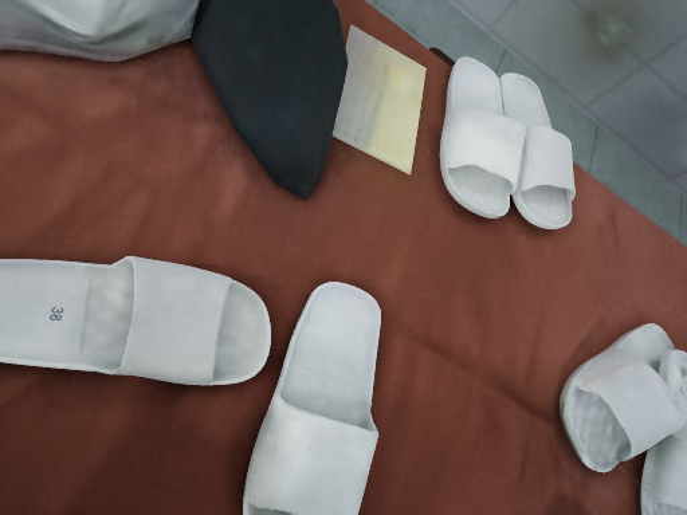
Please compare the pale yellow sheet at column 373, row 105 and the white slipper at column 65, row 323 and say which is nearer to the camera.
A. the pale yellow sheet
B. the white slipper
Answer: B
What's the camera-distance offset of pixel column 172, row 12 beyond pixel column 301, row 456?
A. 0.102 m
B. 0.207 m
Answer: A
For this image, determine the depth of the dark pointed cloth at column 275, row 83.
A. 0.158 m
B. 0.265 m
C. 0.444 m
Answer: C
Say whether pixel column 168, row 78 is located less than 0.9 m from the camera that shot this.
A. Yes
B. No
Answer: A
